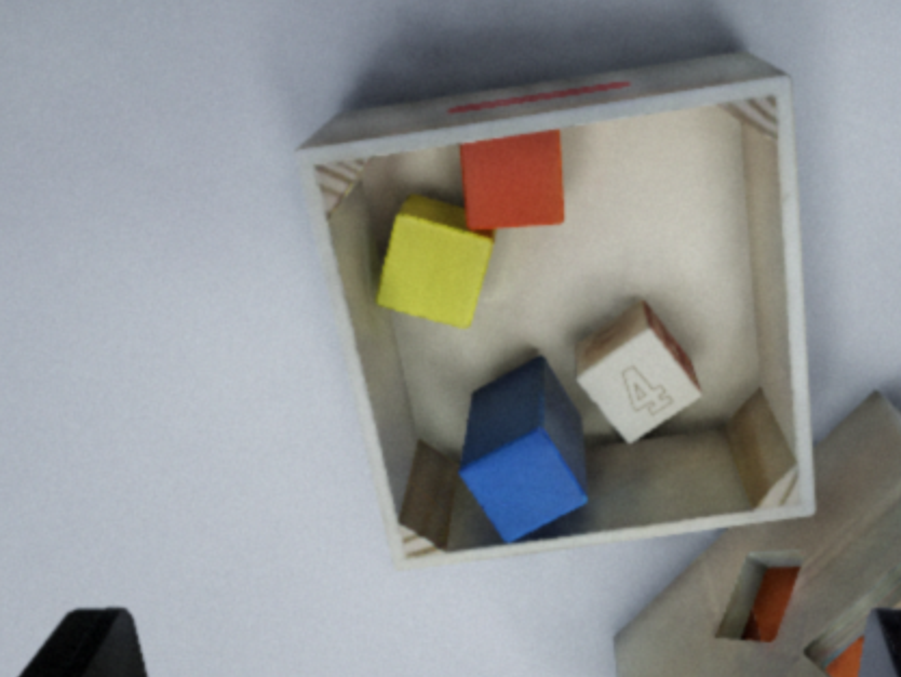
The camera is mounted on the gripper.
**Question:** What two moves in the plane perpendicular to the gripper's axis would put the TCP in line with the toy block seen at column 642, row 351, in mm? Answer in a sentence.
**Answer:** Shift 31 mm right and 42 mm down.

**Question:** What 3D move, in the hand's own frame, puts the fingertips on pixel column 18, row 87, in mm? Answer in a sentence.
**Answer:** The gripper should go 163 mm left, 34 mm up and 225 mm forward.

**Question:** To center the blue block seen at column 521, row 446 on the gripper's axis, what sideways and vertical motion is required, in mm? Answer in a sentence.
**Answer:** Go 6 mm left and 60 mm down.

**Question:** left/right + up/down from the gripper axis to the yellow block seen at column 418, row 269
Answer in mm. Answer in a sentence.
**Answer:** It's 38 mm left and 16 mm down.

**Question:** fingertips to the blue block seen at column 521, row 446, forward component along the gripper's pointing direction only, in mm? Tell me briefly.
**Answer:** 164 mm from the fingertips.

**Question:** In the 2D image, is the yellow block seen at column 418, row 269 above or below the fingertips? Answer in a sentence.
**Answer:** The yellow block seen at column 418, row 269 appears above the fingertips in the 2D image.

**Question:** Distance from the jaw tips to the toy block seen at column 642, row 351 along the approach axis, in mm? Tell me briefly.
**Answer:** 195 mm.

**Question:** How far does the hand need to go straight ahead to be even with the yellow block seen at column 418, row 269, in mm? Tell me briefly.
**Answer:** Looks like 194 mm.

